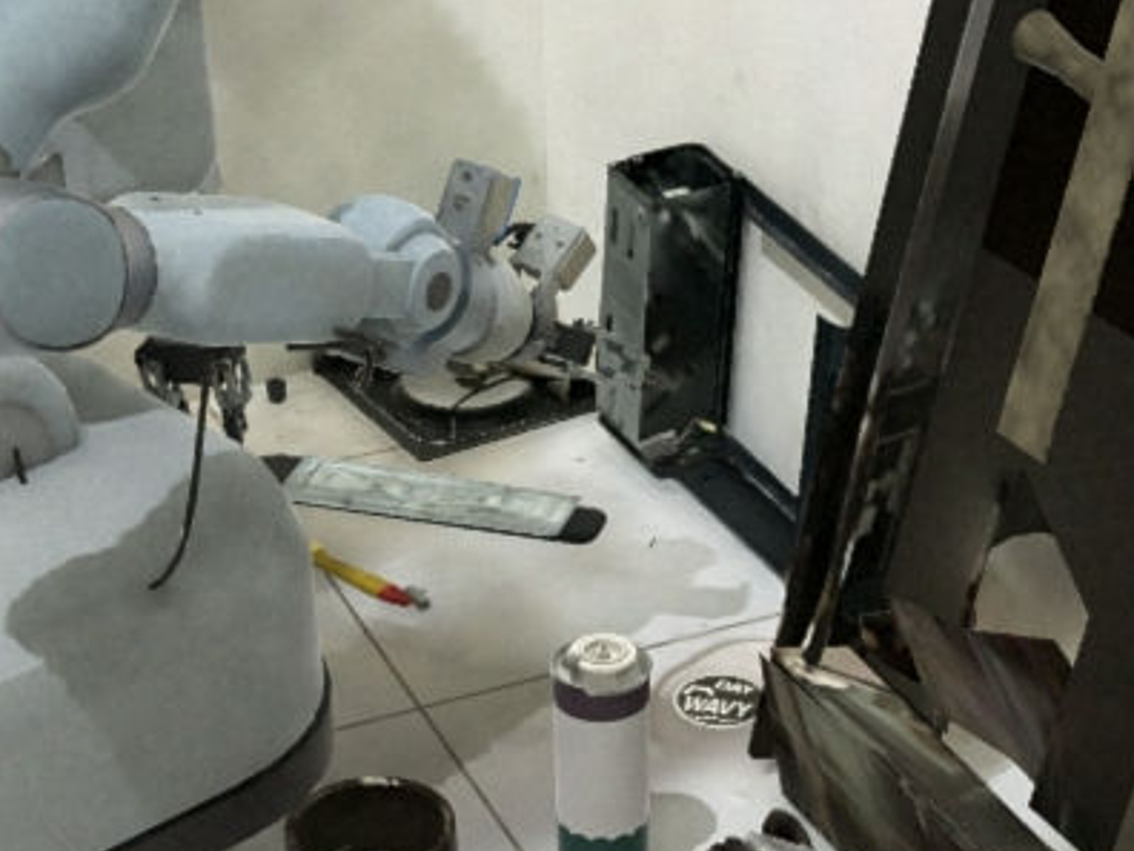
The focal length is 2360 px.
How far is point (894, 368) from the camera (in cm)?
164.1
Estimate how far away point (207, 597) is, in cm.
151.9
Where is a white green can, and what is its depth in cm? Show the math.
Location: (619, 829)
Edges: (556, 767), (649, 767)
Apparent size = 649 − 556 = 93 px
Real size ≈ 6.3 cm
Depth = focal length × real size ÷ apparent size = 2360 × 6.3 ÷ 93 = 159.9 cm
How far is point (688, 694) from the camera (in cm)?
186.2
